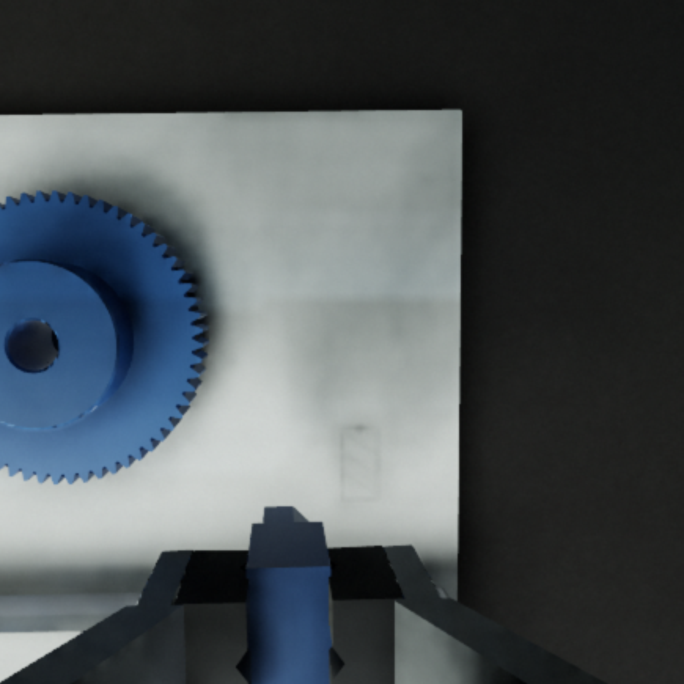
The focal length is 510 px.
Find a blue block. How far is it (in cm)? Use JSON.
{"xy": [283, 667], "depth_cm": 7.3}
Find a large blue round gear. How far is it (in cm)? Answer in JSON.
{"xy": [112, 412], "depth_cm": 10.9}
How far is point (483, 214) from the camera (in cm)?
12.3
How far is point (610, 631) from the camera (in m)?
0.132
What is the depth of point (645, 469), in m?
0.129
